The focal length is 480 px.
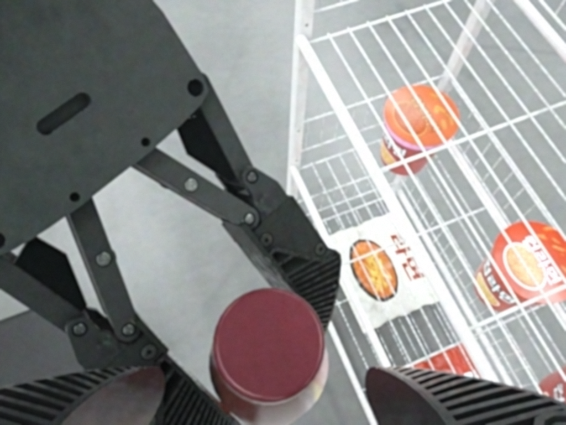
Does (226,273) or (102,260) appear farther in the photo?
(226,273)

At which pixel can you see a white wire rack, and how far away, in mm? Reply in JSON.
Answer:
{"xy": [306, 57], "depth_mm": 496}

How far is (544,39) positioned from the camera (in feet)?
4.25

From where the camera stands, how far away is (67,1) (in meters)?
0.12

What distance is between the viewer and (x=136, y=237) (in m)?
1.05

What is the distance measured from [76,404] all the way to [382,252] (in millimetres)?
867

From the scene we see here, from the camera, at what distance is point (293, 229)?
0.19 m

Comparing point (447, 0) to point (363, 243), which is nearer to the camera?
point (447, 0)

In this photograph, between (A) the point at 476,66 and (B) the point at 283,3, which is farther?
(B) the point at 283,3

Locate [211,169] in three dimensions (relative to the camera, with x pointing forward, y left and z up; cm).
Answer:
(17.2, 2.5, 1.5)

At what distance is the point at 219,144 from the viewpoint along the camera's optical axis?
171 millimetres

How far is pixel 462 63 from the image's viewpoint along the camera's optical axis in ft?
2.23

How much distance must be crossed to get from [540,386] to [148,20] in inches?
25.84

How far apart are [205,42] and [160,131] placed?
1.23m

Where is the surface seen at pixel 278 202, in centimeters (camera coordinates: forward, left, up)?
(18.1, 0.2, 0.4)

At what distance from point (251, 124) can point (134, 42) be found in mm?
1055

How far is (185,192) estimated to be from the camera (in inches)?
6.39

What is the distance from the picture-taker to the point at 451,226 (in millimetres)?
1064
